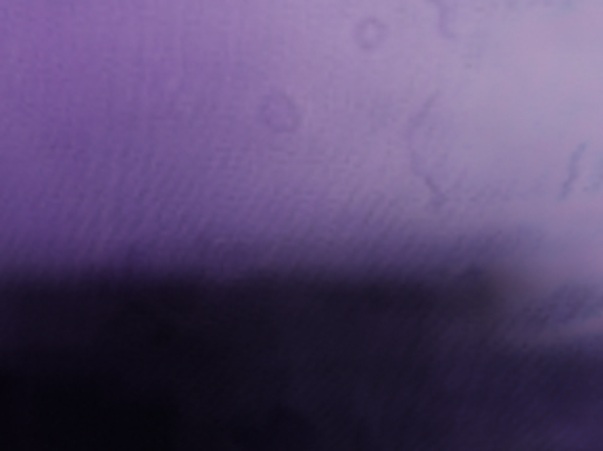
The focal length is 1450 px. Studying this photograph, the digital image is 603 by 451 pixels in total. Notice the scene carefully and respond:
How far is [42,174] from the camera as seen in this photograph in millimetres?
111

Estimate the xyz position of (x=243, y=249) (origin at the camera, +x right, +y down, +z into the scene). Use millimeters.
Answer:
(-5, 2, 116)

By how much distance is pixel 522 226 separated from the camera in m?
0.11

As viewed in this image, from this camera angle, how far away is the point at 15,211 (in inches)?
4.47

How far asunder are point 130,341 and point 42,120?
2.4 centimetres

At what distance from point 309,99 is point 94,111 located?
0.052 ft

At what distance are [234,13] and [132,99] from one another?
0.01 meters

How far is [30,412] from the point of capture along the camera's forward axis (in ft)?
0.42

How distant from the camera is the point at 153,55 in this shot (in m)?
0.10

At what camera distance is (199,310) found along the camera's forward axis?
12.1cm

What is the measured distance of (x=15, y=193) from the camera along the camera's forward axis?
0.11 m

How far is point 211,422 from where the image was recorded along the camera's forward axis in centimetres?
13.0

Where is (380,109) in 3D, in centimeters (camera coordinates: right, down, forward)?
(0.6, -0.8, 10.6)

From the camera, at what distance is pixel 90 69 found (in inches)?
4.10

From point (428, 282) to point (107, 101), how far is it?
0.03m

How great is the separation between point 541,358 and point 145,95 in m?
0.04

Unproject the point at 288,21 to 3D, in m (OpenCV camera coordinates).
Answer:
(-0.001, -0.014, 0.101)
